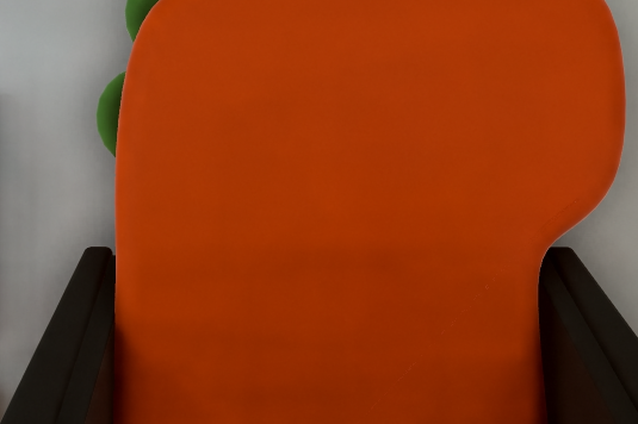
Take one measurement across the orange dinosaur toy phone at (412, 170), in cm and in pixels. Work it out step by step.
Actual span ~ 6.6 cm
Edges: (115, 170), (617, 170)
Span in pixels = 617 - 115 = 502 px
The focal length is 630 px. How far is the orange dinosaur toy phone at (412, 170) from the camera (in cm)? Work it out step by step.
Distance = focal length * actual span / span in pixels = 630 * 6.6 / 502 = 8.3 cm
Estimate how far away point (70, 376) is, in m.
0.075
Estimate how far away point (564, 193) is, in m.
0.083
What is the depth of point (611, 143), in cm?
8.3
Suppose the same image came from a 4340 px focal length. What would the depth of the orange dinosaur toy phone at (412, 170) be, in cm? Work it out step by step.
Distance = focal length * actual span / span in pixels = 4340 * 6.6 / 502 = 57.1 cm
